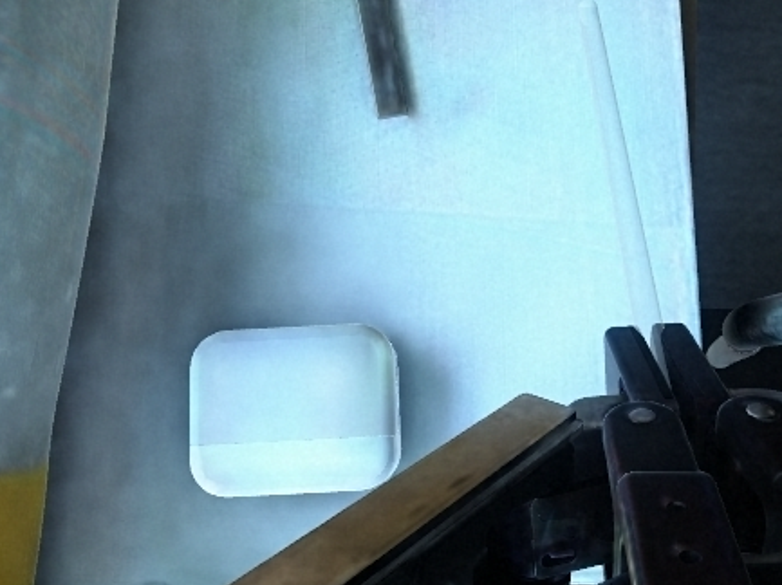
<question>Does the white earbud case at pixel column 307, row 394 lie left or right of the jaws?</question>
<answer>Left.</answer>
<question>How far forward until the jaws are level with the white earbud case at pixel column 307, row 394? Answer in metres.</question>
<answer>Roughly 0.031 metres.</answer>
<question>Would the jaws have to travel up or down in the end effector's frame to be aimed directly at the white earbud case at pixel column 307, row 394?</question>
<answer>Down.</answer>
